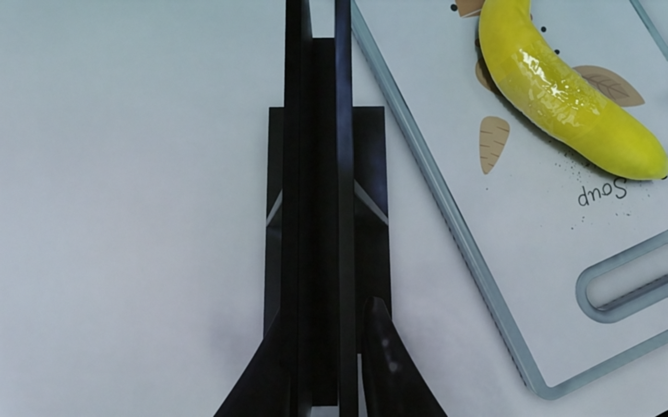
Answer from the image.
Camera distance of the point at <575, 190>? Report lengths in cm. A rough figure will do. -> 23 cm
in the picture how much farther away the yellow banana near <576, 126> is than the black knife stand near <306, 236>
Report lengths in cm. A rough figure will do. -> 11 cm
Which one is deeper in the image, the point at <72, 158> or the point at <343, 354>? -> The point at <72, 158>
